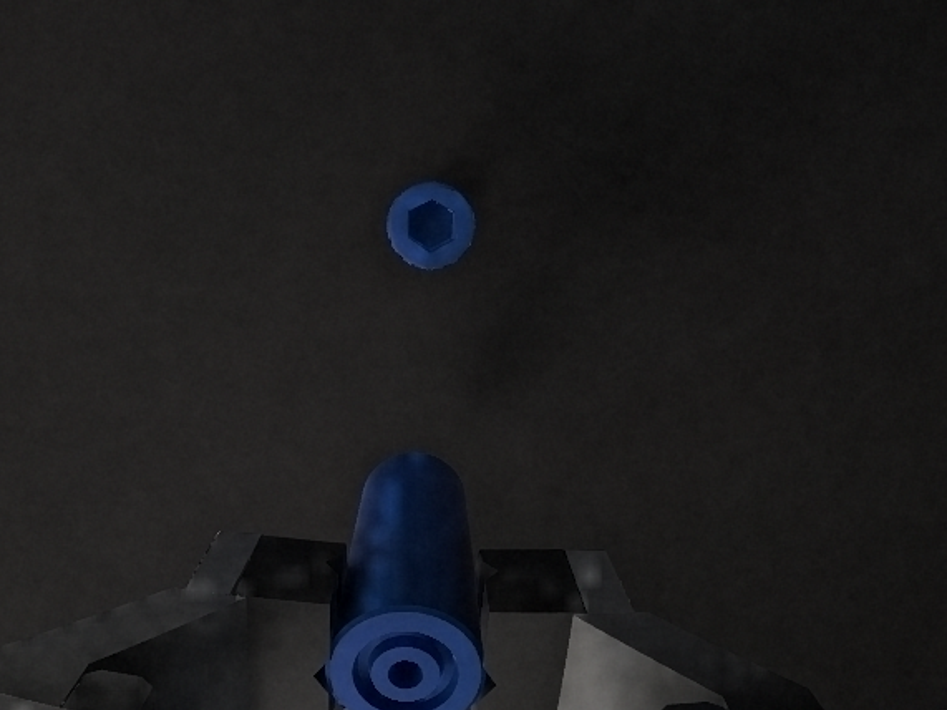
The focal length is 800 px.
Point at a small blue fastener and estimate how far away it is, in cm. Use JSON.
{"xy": [445, 223], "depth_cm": 11.6}
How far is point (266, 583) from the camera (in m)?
0.074
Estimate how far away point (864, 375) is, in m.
0.138
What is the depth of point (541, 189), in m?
0.138
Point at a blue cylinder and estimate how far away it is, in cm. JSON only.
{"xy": [427, 566], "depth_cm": 8.0}
